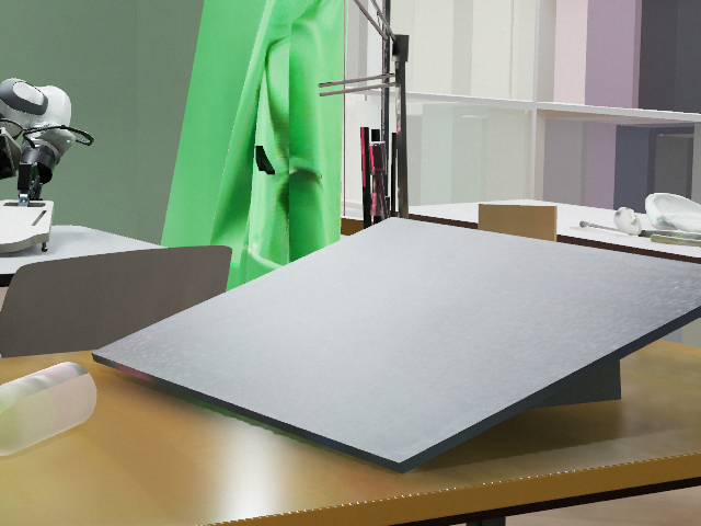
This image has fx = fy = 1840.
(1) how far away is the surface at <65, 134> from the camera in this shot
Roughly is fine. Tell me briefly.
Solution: The depth is 3.9 m.
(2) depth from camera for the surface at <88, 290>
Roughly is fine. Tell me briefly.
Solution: Depth: 3.1 m.
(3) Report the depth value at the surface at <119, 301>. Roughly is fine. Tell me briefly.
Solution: It's roughly 3.2 m from the lens.
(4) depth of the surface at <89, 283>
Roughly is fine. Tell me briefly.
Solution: Its depth is about 3.1 m.
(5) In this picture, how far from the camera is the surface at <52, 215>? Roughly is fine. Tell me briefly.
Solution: Somewhere near 3.8 m.
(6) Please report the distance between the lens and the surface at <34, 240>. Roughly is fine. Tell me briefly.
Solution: 3.7 m from the camera.
